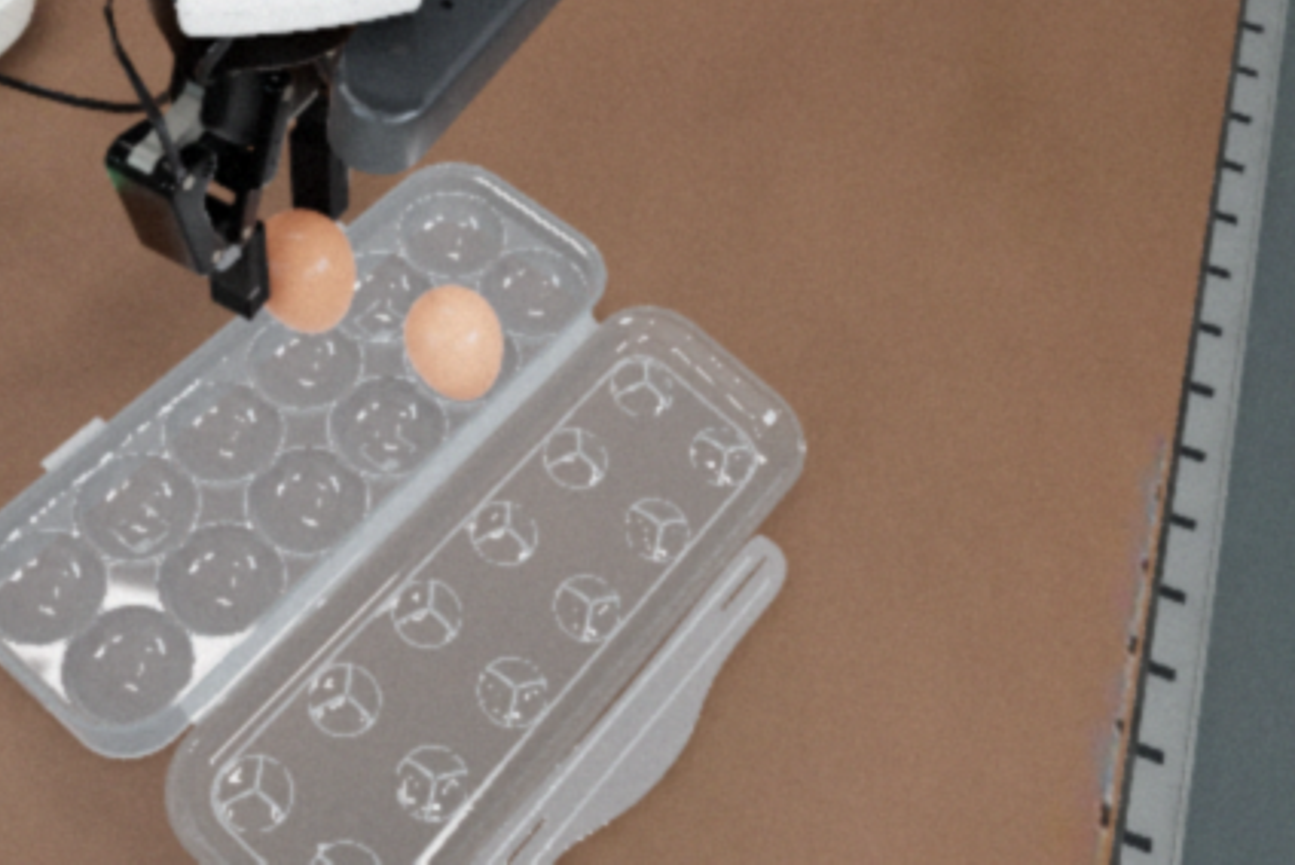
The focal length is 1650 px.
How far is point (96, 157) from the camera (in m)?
0.786
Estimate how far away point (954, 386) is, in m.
0.741
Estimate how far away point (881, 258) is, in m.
0.784
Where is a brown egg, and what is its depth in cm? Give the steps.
Pixel: (300, 273)
Endpoints: (307, 332), (311, 211)
Span in pixels = √((311 - 307)² + (332 - 211)²) = 121 px
Real span ≈ 4.7 cm
Distance = focal length × real span / span in pixels = 1650 × 4.7 / 121 = 64.1 cm
